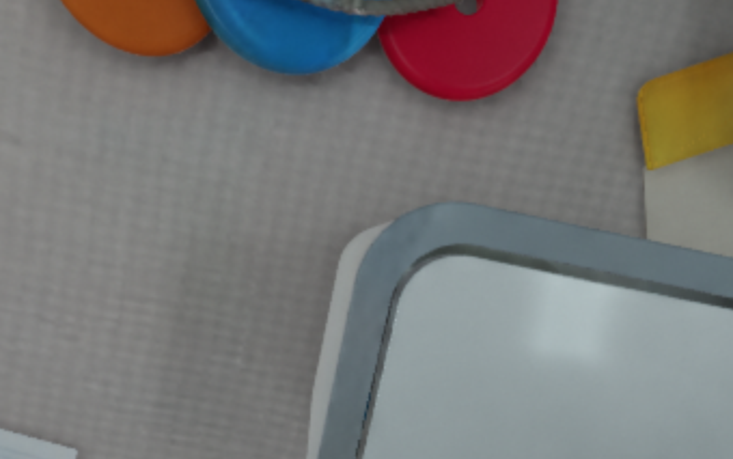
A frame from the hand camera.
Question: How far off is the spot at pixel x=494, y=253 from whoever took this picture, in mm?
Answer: I'd say 297 mm.

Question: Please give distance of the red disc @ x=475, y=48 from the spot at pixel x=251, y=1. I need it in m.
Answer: ~0.117 m

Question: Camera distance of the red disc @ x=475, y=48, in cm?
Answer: That's 29.9 cm.

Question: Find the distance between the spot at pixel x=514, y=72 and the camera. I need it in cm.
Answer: About 30.1 cm.

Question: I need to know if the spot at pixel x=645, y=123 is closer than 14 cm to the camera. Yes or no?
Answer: no

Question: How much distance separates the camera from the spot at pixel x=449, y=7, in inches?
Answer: The depth is 11.7 in.

